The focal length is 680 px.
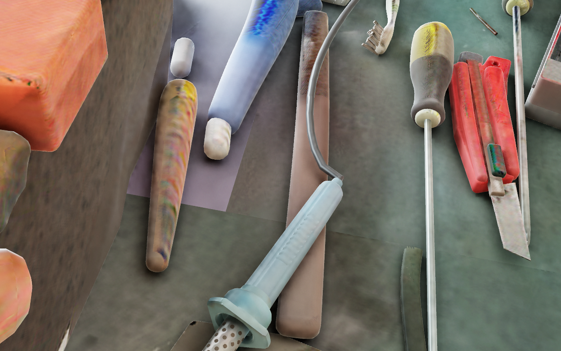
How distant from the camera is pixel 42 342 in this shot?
32.2cm

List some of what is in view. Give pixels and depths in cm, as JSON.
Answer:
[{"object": "soldering iron", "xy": [240, 320], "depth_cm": 33.4}, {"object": "red utility knife", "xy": [490, 168], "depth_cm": 44.7}, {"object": "brown-orange tapered stick", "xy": [167, 186], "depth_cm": 41.0}, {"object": "dark curved strip", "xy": [413, 313], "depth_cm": 37.8}]

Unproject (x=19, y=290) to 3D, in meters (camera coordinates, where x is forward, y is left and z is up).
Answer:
(0.181, 0.069, -0.030)

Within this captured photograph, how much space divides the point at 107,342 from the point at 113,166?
0.094m

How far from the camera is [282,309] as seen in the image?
36.2cm

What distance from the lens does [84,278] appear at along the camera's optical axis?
362 mm

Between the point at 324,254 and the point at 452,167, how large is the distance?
0.391 ft

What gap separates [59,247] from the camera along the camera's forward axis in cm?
32.0

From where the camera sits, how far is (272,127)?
0.479 meters

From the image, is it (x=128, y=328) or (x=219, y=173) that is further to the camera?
(x=219, y=173)

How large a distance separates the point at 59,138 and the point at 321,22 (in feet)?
1.121

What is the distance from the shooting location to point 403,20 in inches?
22.86

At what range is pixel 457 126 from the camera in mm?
476

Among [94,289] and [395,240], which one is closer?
[94,289]

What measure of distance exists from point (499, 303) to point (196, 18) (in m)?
0.329

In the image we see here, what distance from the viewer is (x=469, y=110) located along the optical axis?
1.582 feet

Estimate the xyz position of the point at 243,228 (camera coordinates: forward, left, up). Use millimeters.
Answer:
(417, 23, -32)

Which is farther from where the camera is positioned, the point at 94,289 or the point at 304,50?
the point at 304,50
